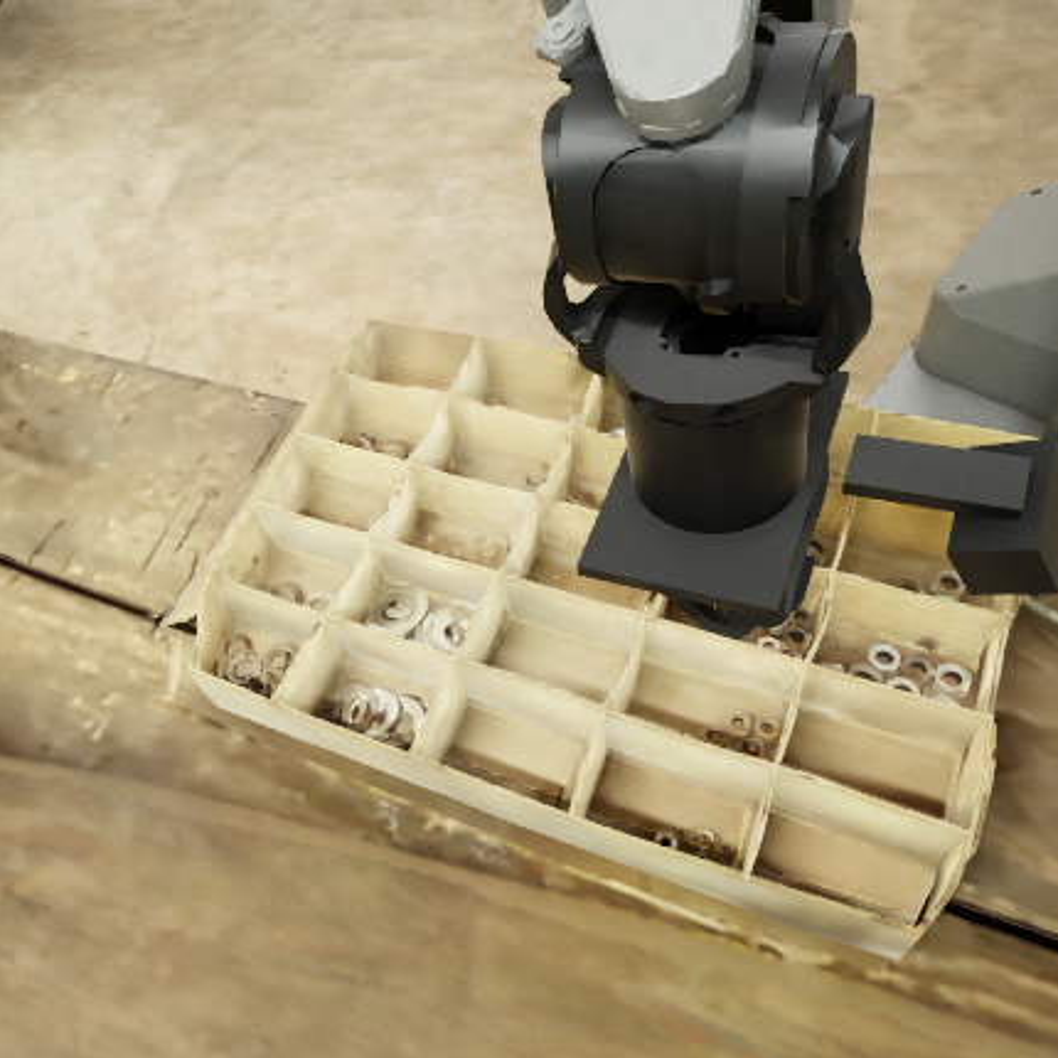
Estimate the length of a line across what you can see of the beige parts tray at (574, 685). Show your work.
Actual size ≈ 34.0 cm
Edge pixels: (207, 557), (996, 704)
Apparent size = √((996 - 207)² + (704 - 557)²) = 803 px
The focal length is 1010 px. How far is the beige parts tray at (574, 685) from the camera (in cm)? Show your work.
Distance = focal length × actual size / apparent size = 1010 × 34.0 / 803 = 42.8 cm
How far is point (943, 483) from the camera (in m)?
0.301
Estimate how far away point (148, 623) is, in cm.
50.3
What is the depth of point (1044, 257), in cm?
105.4
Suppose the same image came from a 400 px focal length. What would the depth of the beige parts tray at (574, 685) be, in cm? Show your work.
Distance = focal length × actual size / apparent size = 400 × 34.0 / 803 = 16.9 cm
